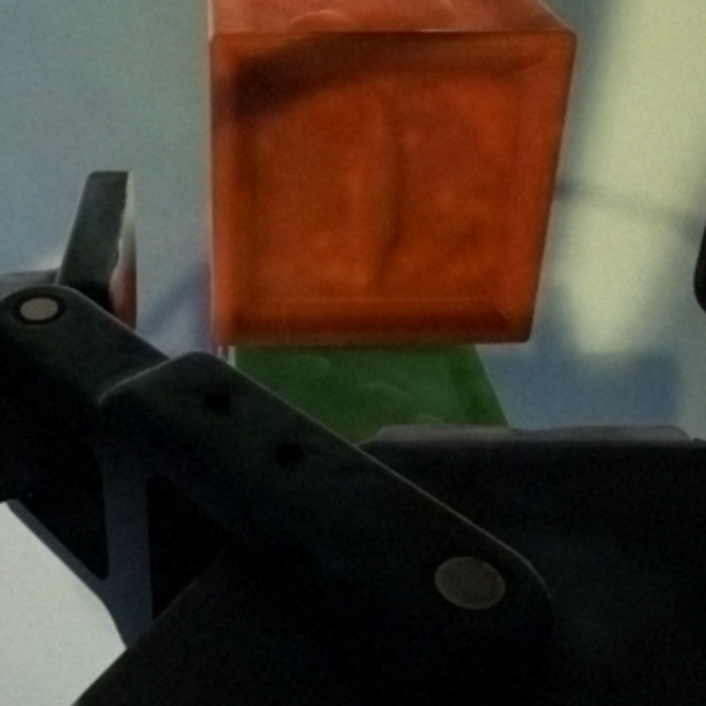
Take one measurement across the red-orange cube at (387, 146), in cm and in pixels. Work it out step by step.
Real size ≈ 5.3 cm
Endpoints: (210, 146), (560, 146)
Size in pixels = 560 - 210 = 350 px
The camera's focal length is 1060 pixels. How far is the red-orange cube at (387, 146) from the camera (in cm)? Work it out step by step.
Depth = focal length × real size / size in pixels = 1060 × 5.3 / 350 = 16.1 cm
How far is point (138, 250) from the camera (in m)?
0.291
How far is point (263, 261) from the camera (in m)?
0.173
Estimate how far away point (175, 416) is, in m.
0.091
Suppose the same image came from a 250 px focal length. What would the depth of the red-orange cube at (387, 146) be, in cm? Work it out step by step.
Depth = focal length × real size / size in pixels = 250 × 5.3 / 350 = 3.8 cm
